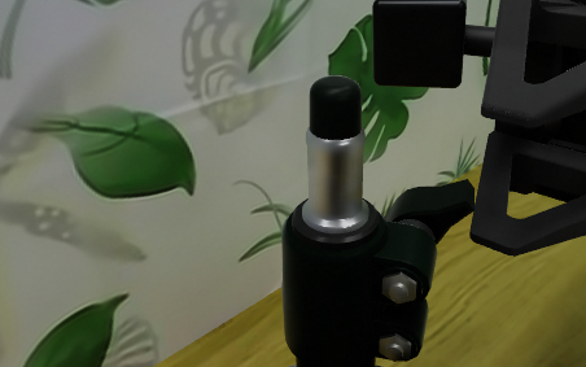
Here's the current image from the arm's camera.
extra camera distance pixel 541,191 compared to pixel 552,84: 3.0 in
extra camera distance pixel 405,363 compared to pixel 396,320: 12.8 in
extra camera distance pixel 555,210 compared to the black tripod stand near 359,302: 1.4 in
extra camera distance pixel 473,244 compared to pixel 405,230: 17.7 in
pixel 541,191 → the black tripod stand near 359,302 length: 4.8 in
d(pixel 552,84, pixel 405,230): 2.2 in
